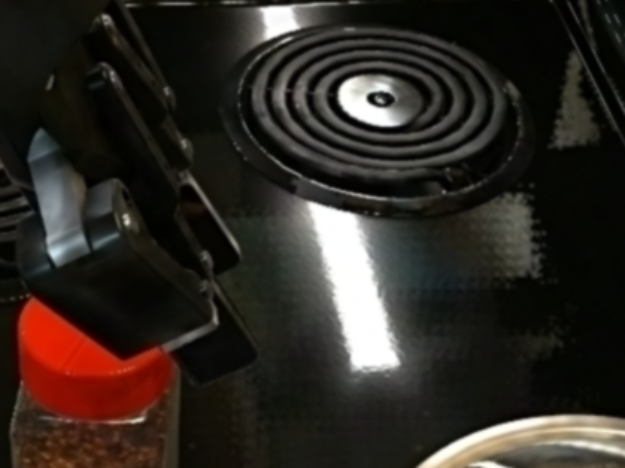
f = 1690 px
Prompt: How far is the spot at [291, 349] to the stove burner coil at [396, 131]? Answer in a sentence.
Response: The direct distance between the spot at [291, 349] and the stove burner coil at [396, 131] works out to 18.2 cm.

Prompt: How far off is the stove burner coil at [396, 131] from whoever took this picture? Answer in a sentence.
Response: From the lens, the stove burner coil at [396, 131] is about 95.4 cm away.

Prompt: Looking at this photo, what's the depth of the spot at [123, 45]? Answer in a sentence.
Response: Judging by eye, the spot at [123, 45] is 45.3 cm from the camera.

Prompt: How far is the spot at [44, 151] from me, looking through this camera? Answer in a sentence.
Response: In this image, the depth of the spot at [44, 151] is roughly 40.5 cm.

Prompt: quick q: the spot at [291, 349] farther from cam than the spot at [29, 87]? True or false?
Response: True.

